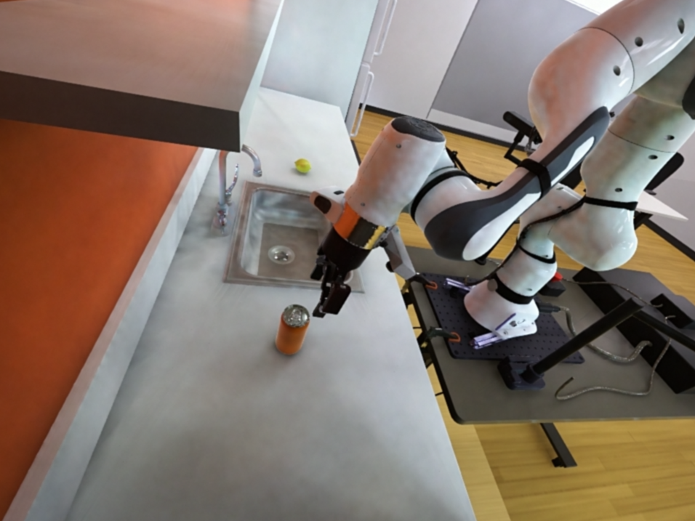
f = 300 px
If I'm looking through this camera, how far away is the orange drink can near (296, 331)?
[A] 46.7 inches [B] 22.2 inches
B
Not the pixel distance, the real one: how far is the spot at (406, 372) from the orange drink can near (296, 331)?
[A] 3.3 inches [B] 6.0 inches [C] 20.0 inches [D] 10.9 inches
D
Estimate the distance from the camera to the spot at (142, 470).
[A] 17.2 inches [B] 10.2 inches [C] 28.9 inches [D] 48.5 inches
A
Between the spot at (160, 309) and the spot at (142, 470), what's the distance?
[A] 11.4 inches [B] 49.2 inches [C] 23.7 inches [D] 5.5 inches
A
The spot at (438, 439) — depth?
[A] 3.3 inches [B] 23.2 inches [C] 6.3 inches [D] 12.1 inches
B
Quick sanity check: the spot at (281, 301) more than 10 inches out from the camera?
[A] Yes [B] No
A
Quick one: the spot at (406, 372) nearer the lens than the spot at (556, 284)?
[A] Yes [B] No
A
